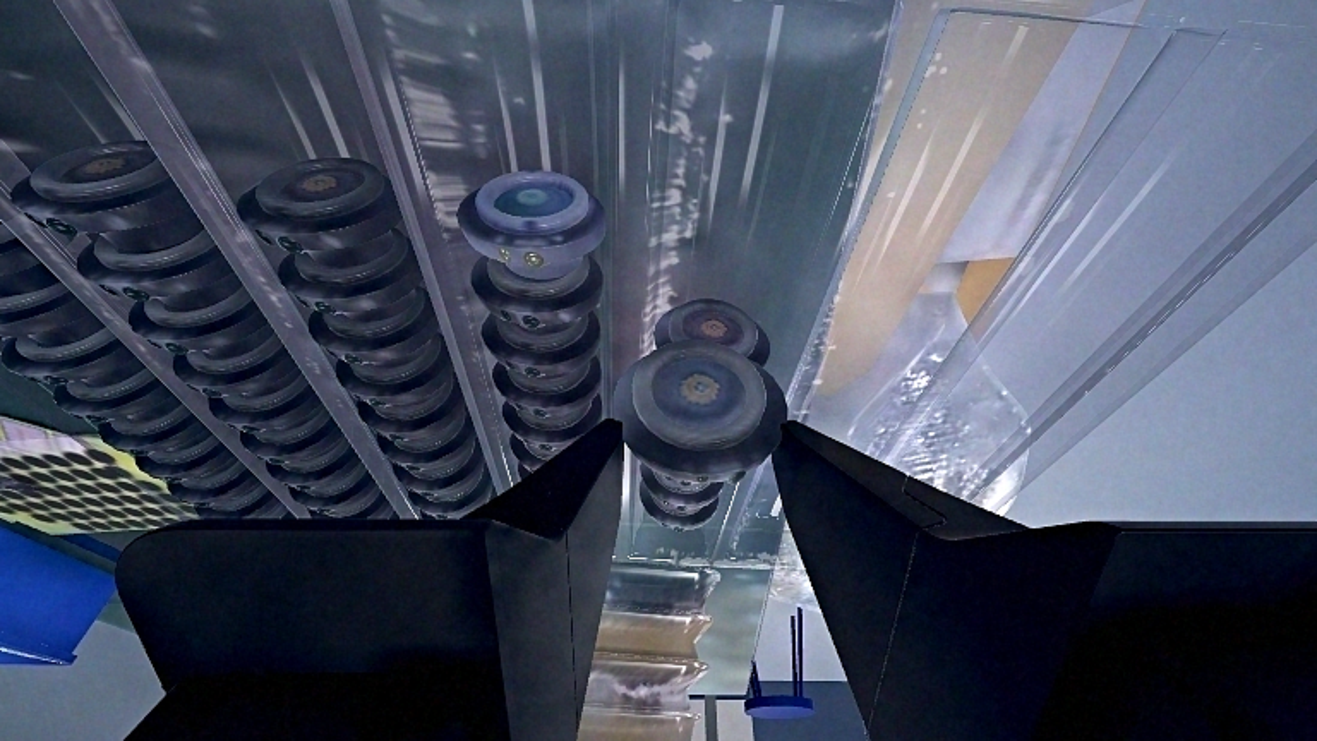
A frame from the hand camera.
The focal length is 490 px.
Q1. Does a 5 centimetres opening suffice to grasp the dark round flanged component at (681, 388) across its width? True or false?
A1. True.

